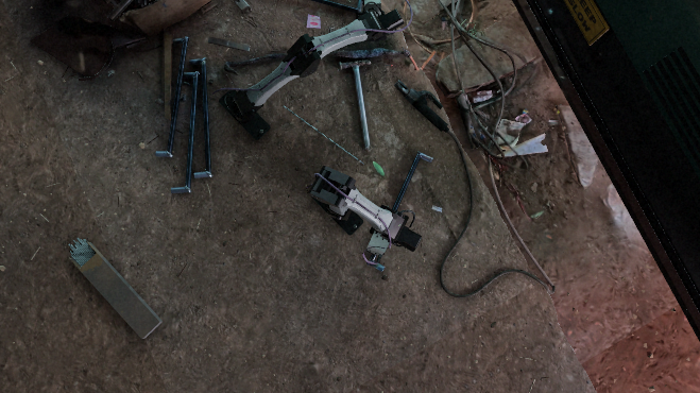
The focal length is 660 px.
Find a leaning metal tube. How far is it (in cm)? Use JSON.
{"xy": [114, 14], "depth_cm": 220.6}
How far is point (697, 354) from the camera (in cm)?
246.2
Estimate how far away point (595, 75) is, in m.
2.21
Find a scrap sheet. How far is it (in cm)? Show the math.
Pixel: (67, 37)
Opposite edges: (77, 71), (93, 21)
Apparent size = √((93 − 77)² + (71 − 21)²) = 52 px
True size ≈ 18.9 cm
Distance = focal length × true size ÷ apparent size = 660 × 18.9 ÷ 52 = 239.9 cm
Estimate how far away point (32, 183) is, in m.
2.20
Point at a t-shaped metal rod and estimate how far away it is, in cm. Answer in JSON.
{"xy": [361, 112], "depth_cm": 234.0}
